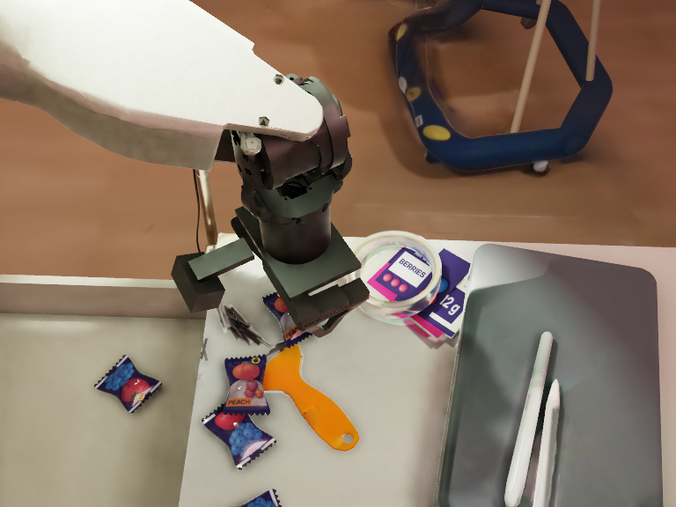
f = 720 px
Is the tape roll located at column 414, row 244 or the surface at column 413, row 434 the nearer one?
the surface at column 413, row 434

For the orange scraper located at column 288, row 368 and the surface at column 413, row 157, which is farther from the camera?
the surface at column 413, row 157

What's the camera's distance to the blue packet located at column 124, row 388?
around 0.724 m

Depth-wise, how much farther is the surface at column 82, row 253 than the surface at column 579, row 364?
around 0.992 m

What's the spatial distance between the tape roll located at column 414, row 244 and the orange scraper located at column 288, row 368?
around 0.179 m

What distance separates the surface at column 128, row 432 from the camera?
around 0.712 m

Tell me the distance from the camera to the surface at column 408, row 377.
around 0.653 m

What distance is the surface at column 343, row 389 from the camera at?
around 0.644 m

